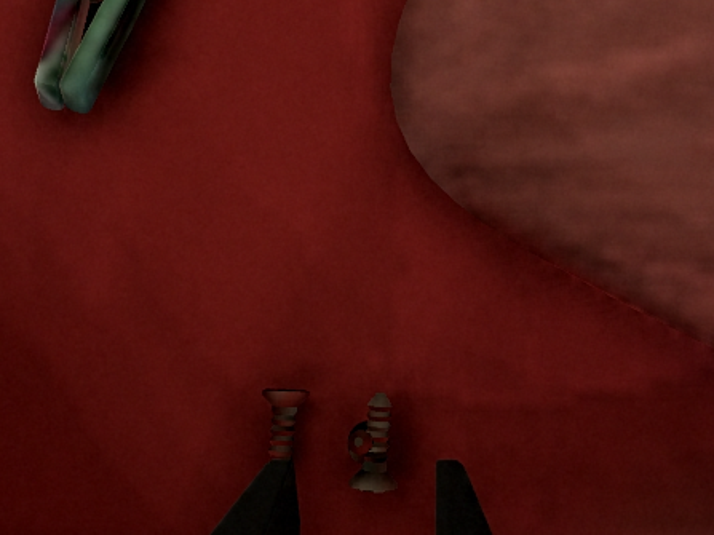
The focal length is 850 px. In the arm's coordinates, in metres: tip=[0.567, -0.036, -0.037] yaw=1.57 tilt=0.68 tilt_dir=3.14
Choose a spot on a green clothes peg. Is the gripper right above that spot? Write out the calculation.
Green clothes peg: pixel (74, 75)
Going straight down, the gripper lands at: (380, 461)
Offset right in the picture ~ -0.053 m
Offset up in the picture ~ 0.063 m
Picture right, in the arm's axes = (cos(yaw), sin(yaw)) = (cos(1.57), sin(1.57)) = (0.001, 1.000)
Picture up, in the arm's axes = (-sin(yaw), cos(yaw)) = (-1.000, 0.001)
Move = offset right * picture right + offset up * picture up = -0.053 * (0.001, 1.000) + 0.063 * (-1.000, 0.001) = (-0.063, -0.053) m
New position = tip + move = (0.567, -0.036) + (-0.063, -0.053) = (0.504, -0.089) m
Distance to move = sqrt((-0.063)**2 + (-0.053)**2) = 0.082 m
Lined up (within 0.02 m)? 0.082 >= 0.02, so no
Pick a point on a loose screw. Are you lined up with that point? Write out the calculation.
Loose screw: pixel (285, 416)
Going straight down, the gripper lands at: (380, 461)
Offset right in the picture ~ -0.017 m
Offset up in the picture ~ 0.007 m
Picture right, in the arm's axes = (cos(yaw), sin(yaw)) = (cos(1.57), sin(1.57)) = (0.001, 1.000)
Picture up, in the arm's axes = (-sin(yaw), cos(yaw)) = (-1.000, 0.001)
Move = offset right * picture right + offset up * picture up = -0.017 * (0.001, 1.000) + 0.007 * (-1.000, 0.001) = (-0.007, -0.017) m
New position = tip + move = (0.567, -0.036) + (-0.007, -0.017) = (0.560, -0.053) m
Distance to move = sqrt((-0.007)**2 + (-0.017)**2) = 0.018 m
Lined up (within 0.02 m)? 0.018 < 0.02, so yes
